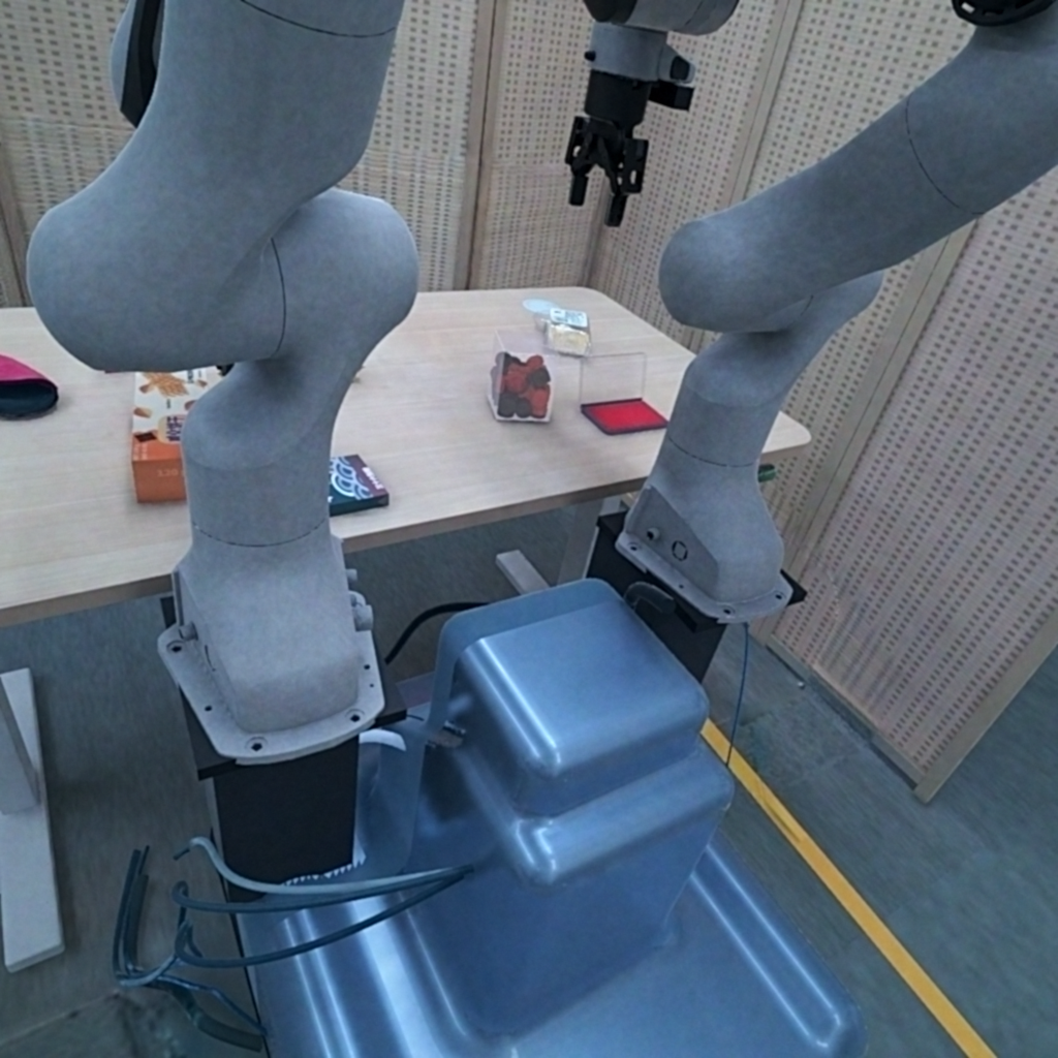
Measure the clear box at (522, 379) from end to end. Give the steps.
Real size ≈ 13.1 cm
Edges: (517, 420), (528, 332)
Apparent size = √((528 − 517)² + (420 − 332)²) = 89 px
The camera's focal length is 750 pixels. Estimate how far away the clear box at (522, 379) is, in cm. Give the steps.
Depth = focal length × real size / apparent size = 750 × 13.1 / 89 = 110.4 cm
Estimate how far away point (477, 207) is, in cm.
179.0
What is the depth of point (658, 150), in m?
1.928
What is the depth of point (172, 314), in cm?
44.0
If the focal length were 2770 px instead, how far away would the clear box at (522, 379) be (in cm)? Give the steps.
Depth = focal length × real size / apparent size = 2770 × 13.1 / 89 = 407.7 cm
